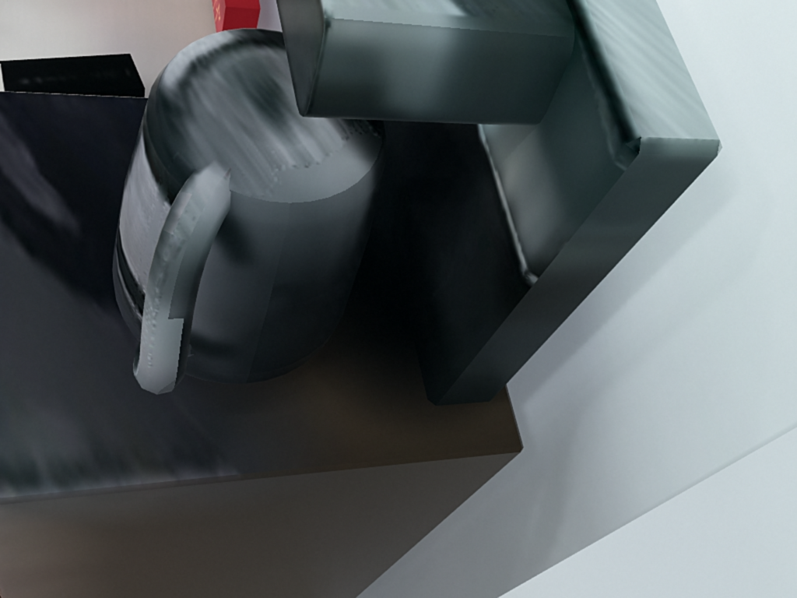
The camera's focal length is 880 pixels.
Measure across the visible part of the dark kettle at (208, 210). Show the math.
Physical size ~ 13.5 cm
Edges: (123, 191), (366, 245)
Apparent size = sqrt((366 - 123)**2 + (245 - 191)**2) = 249 px
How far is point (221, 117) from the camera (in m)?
0.43
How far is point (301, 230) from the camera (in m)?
0.44
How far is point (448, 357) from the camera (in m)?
0.55
